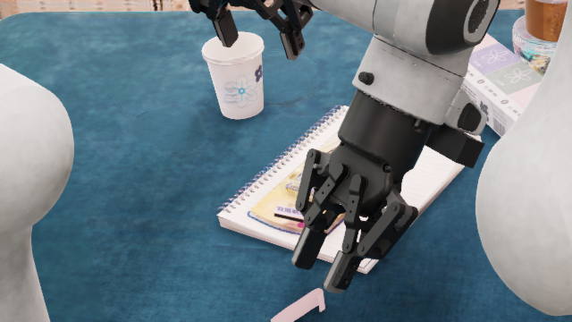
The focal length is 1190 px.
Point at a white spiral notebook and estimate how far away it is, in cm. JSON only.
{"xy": [248, 226], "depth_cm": 121.0}
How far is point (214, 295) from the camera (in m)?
1.143
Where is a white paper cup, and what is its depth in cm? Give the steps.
Pixel: (243, 87)
Endpoints: (210, 75), (262, 75)
Size in pixels = 262 - 210 = 52 px
True size ≈ 6.1 cm
Depth = focal length · true size / size in pixels = 1190 · 6.1 / 52 = 139.6 cm
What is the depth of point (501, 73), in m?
1.345
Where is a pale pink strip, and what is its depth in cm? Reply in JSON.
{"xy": [296, 309], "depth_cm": 109.3}
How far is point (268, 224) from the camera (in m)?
1.208
